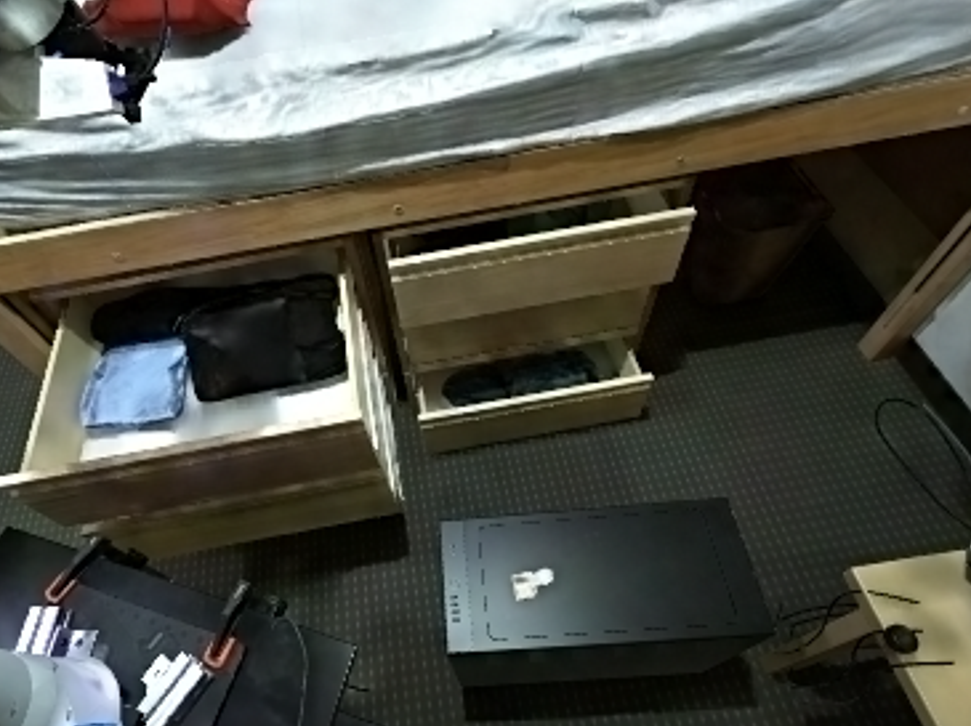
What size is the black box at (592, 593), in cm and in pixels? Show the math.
Actual size ≈ 53.8 cm
Edge pixels: (444, 606), (757, 580)
Size in the image = √((757 − 444)² + (606 − 580)²) = 314 px
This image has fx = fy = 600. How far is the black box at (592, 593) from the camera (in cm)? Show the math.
Depth = focal length × actual size / size in the image = 600 × 53.8 / 314 = 102.8 cm
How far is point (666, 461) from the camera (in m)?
1.64
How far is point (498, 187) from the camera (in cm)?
105.5
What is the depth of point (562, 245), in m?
1.19
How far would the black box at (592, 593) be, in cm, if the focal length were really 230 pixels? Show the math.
Depth = focal length × actual size / size in the image = 230 × 53.8 / 314 = 39.4 cm
